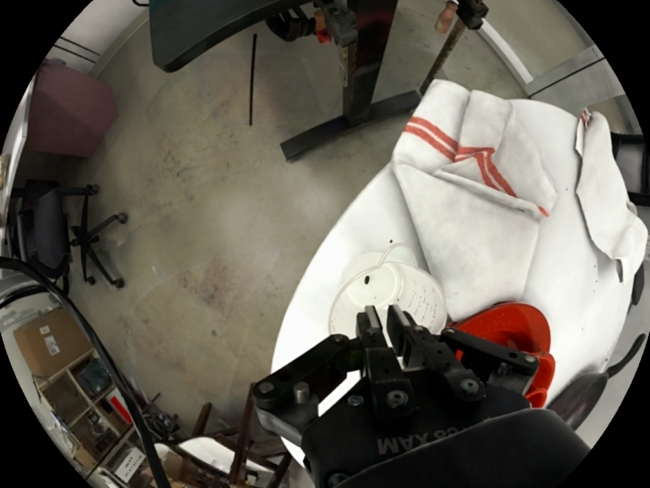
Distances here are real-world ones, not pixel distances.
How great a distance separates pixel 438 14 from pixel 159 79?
168.1cm

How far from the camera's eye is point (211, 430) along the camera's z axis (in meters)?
1.227

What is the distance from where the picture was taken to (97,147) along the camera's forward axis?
956 mm

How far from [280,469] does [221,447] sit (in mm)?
305

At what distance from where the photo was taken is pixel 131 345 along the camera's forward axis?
1.152 m

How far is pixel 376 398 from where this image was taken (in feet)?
0.198

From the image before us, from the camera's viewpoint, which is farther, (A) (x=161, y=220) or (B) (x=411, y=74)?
(A) (x=161, y=220)

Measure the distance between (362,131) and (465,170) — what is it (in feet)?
2.662

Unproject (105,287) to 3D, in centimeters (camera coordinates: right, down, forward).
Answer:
(-156.2, 30.9, 109.8)

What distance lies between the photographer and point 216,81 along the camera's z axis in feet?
2.884

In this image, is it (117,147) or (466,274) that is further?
(117,147)

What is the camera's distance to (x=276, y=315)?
1.030 meters

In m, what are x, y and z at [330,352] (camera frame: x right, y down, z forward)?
(0.002, 0.050, 0.098)

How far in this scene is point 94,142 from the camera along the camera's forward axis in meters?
0.905

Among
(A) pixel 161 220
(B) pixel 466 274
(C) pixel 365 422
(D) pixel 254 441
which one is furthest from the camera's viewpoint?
(D) pixel 254 441

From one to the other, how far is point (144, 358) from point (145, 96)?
1.742 meters

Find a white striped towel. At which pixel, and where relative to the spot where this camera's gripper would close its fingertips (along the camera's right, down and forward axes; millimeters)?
[452, 190], offset (74, -101, 22)

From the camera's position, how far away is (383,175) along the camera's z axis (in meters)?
0.210
